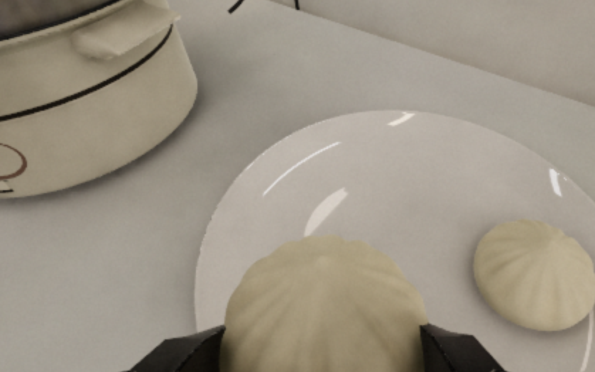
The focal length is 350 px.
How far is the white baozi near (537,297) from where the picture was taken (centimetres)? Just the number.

20.7

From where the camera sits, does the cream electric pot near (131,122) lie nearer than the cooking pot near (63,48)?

No

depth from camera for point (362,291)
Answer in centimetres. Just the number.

11.2

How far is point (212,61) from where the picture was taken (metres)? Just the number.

0.514

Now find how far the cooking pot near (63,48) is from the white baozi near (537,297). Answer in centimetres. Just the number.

38.3

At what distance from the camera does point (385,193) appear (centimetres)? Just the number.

31.5

